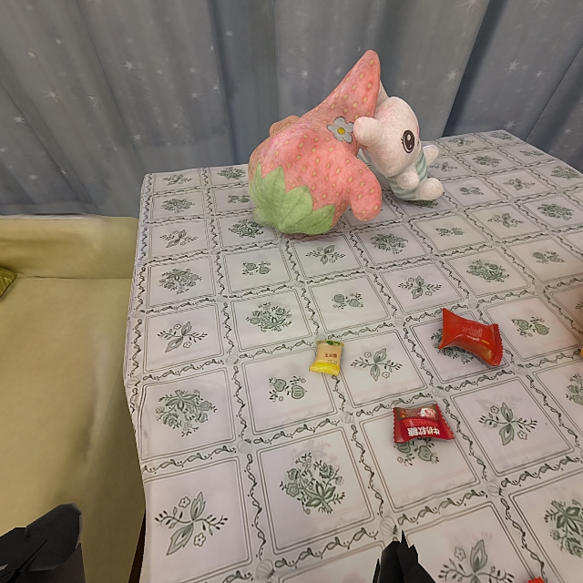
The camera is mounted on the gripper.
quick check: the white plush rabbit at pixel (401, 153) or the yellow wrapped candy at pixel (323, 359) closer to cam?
The yellow wrapped candy
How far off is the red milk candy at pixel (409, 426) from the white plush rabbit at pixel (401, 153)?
35.3 cm
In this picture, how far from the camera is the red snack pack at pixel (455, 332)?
32.9 cm
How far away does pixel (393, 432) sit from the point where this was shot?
28.5 cm
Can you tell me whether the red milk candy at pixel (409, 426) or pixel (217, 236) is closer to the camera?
The red milk candy at pixel (409, 426)
